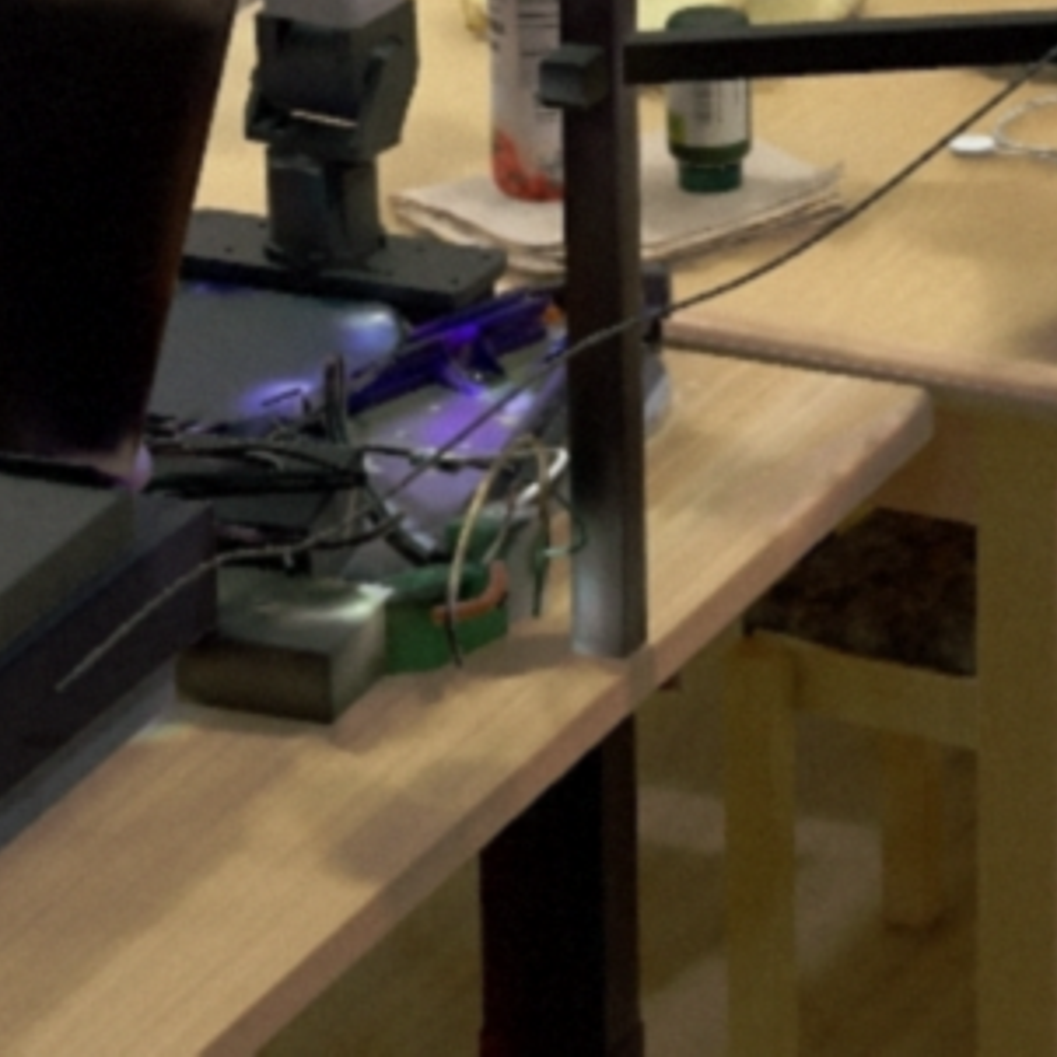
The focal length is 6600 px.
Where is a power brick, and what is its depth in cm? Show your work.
Location: (309, 624)
Edges: (203, 634), (384, 660)
Span in pixels = √((384 − 203)² + (660 − 634)²) = 183 px
Physical span ≈ 9.5 cm
Distance = focal length × physical span ÷ span in pixels = 6600 × 9.5 ÷ 183 = 342.6 cm
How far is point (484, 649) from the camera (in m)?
3.310
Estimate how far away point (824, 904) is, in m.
4.763
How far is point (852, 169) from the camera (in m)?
3.968
